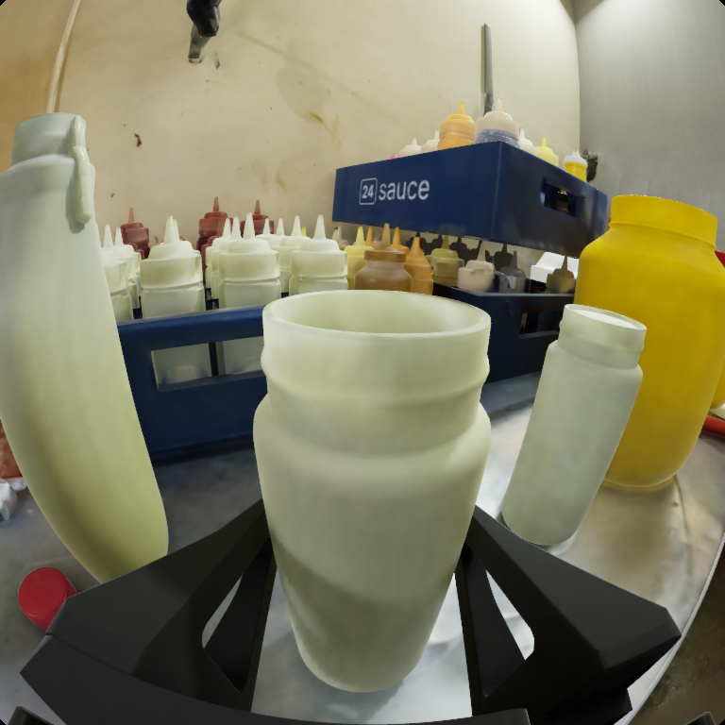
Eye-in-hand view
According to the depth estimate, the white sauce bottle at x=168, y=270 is 237 millimeters from the camera.
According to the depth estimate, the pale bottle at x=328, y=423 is 60 millimeters from the camera.
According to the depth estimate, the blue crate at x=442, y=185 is 399 millimeters from the camera.
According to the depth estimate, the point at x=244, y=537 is 71 millimeters from the camera.
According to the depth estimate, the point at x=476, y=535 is 81 millimeters from the camera.
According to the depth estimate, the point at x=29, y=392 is 79 millimeters from the camera.
